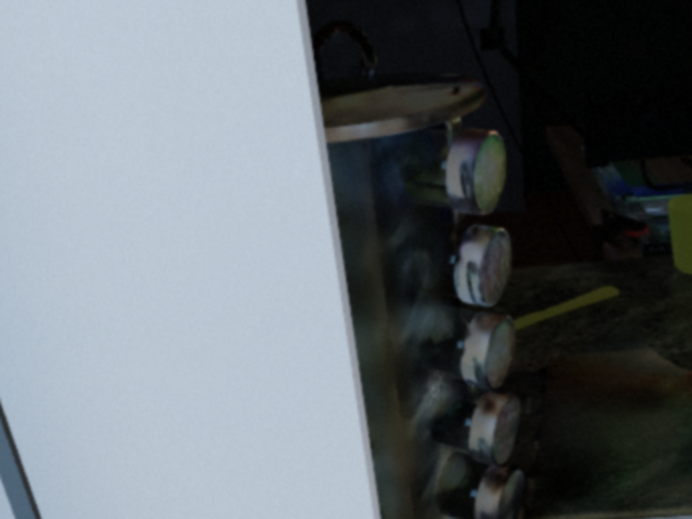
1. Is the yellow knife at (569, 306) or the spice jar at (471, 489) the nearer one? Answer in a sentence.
Of the yellow knife at (569, 306) and the spice jar at (471, 489), the one in front from the camera's view is the spice jar.
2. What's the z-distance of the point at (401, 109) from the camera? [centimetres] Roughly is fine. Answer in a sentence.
Relative to the camera, the point at (401, 109) sits at a depth of 41 centimeters.
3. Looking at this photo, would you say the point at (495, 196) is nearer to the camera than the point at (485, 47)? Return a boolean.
True
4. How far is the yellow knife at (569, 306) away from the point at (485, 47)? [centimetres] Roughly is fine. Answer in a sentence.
The Euclidean distance from the yellow knife at (569, 306) to the point at (485, 47) measures 71 centimeters.
